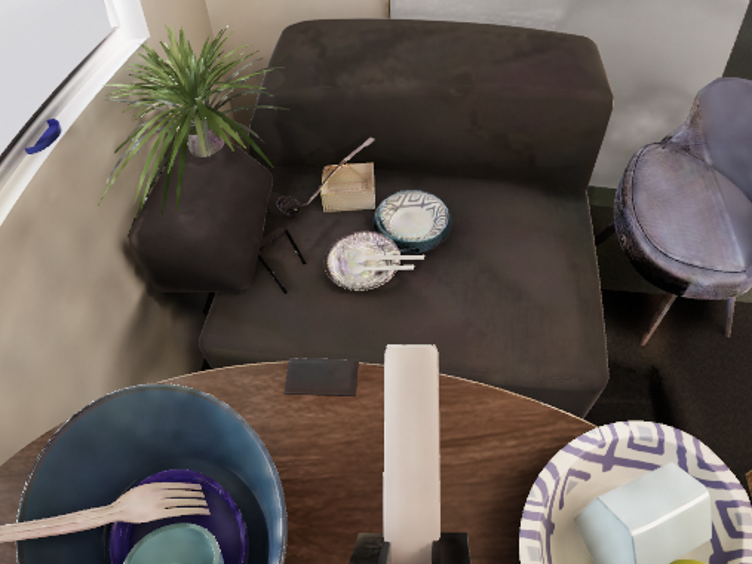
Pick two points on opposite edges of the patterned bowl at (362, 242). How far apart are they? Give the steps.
Real size ≈ 18.2 cm
Edges: (323, 261), (400, 261)
Size in pixels = 400 - 323 = 77 px
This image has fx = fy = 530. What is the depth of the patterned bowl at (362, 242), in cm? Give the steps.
Distance = focal length · real size / size in pixels = 530 · 18.2 / 77 = 125.3 cm
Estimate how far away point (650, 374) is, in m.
1.598
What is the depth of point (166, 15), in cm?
117.0
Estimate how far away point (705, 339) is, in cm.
167.8
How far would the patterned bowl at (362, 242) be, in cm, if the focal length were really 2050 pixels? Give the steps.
Distance = focal length · real size / size in pixels = 2050 · 18.2 / 77 = 484.5 cm
